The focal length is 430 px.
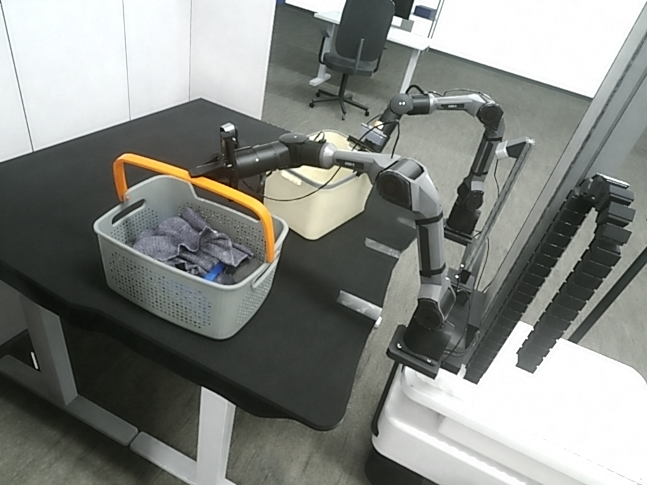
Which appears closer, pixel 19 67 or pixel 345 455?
pixel 19 67

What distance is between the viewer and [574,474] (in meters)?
1.057

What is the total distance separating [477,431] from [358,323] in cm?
47.8

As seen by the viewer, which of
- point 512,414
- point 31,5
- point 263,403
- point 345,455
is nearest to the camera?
point 263,403

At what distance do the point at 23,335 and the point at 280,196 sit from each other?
121.9 cm

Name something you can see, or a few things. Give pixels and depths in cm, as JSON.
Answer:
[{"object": "grey plastic laundry basket", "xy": [170, 193], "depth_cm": 107.2}]

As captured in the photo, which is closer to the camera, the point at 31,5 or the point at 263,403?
the point at 263,403

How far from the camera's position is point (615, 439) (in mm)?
1115

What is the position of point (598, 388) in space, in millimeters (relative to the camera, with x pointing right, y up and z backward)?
(808, -430, -1252)

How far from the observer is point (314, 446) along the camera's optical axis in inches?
61.34

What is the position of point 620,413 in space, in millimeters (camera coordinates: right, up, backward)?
(830, -479, -1190)

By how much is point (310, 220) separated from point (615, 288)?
4.413 ft

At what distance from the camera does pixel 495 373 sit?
1223 mm

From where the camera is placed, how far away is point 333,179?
1.540 m

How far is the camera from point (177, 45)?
1.848m

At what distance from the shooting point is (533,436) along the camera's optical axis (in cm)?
109.1

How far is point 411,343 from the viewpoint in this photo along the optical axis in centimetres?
94.4

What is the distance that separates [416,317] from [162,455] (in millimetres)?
1035
